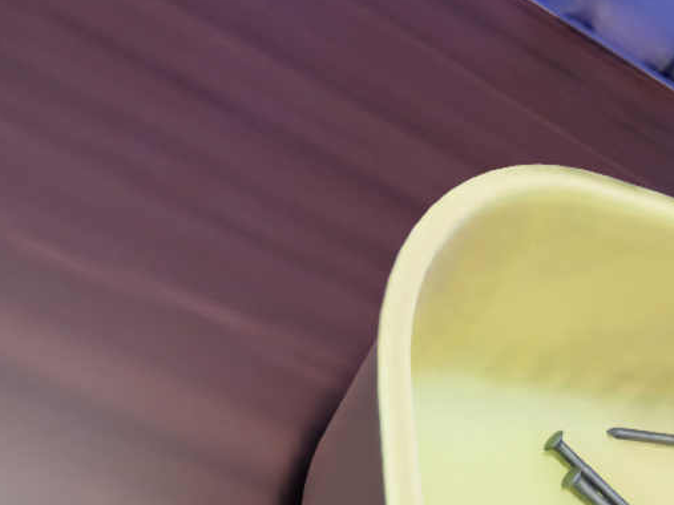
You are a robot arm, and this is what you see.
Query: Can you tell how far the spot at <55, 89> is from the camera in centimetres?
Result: 19.3
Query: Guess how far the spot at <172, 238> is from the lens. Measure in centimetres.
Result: 18.2
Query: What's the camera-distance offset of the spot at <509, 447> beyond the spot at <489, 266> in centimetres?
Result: 3.1
